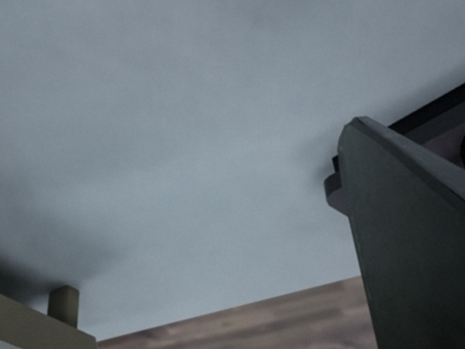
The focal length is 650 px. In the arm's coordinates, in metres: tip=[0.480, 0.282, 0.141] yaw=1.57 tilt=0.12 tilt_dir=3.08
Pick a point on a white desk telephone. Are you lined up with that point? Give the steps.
White desk telephone: pixel (12, 329)
Going straight down, the gripper lands: above the picture
Gap right in the picture: about -0.075 m
Gap up in the picture: about -0.245 m
Picture right, in the arm's axes = (cos(yaw), sin(yaw)) = (cos(1.57), sin(1.57)) = (0.001, 1.000)
Picture up, in the arm's axes = (-sin(yaw), cos(yaw)) = (-1.000, 0.001)
Move = gap right * picture right + gap up * picture up = -0.075 * (0.001, 1.000) + (-0.245) * (-1.000, 0.001) = (0.245, -0.075) m
New position = tip + move = (0.480, 0.282) + (0.245, -0.075) = (0.725, 0.207) m
Length of the move = sqrt(0.245^2 + (-0.075)^2) = 0.256 m
Lined up (within 0.02 m)? 0.256 >= 0.02, so no
